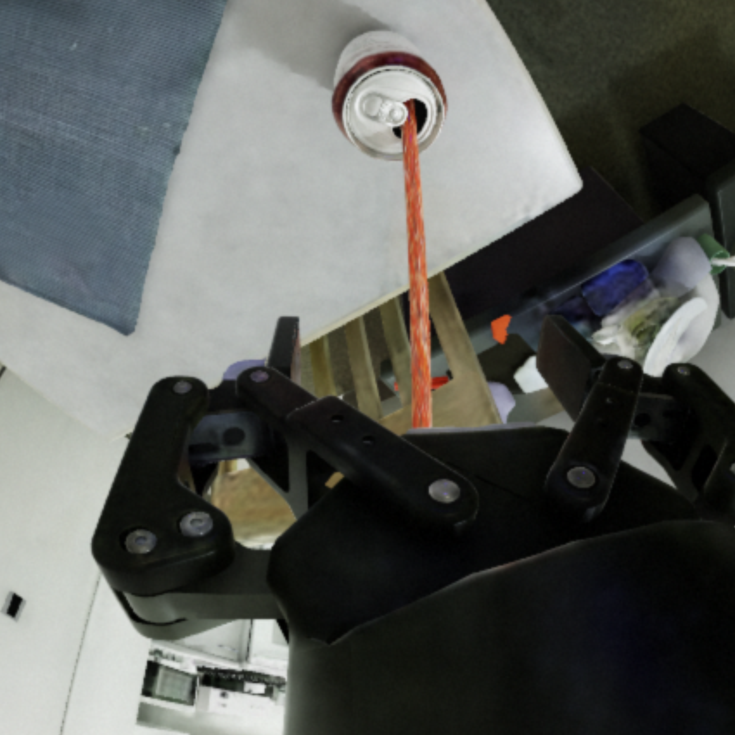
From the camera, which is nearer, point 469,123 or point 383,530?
point 383,530

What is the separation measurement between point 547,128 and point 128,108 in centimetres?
35.4

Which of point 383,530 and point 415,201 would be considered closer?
point 383,530

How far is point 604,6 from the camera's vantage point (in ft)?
2.56

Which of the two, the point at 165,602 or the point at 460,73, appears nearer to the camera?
the point at 165,602

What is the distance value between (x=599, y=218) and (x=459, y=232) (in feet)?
2.50

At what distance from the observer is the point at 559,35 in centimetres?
84.6

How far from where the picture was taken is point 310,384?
1.72 m

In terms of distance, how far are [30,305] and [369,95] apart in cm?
49.2

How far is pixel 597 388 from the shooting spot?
10.1 cm

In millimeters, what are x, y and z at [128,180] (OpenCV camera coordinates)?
(-214, -159, 356)

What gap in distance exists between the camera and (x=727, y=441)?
0.291 feet

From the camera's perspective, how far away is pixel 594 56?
0.88 meters

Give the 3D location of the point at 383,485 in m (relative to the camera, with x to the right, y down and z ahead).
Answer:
(0.003, 0.020, 0.078)

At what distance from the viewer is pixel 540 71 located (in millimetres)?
917

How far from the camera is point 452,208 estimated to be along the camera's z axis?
392mm

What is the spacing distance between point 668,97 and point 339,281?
1164 millimetres

